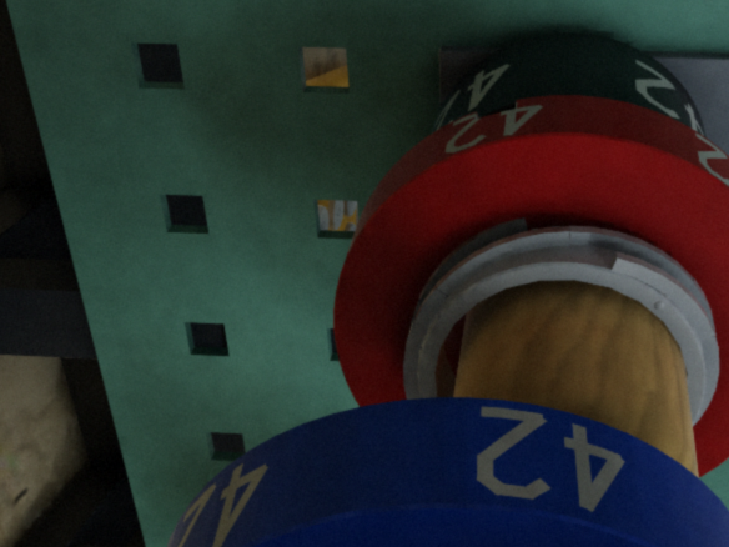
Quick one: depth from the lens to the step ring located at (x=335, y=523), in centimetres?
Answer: About 8.3 centimeters.
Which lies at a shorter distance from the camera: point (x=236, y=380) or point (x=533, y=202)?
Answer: Point (x=533, y=202).
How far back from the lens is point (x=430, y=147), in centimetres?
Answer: About 14.3 centimeters.
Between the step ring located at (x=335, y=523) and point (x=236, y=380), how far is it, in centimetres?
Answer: About 15.6 centimeters.
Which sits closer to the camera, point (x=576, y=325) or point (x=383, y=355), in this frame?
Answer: Point (x=576, y=325).
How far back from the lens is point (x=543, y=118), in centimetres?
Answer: About 13.6 centimeters.
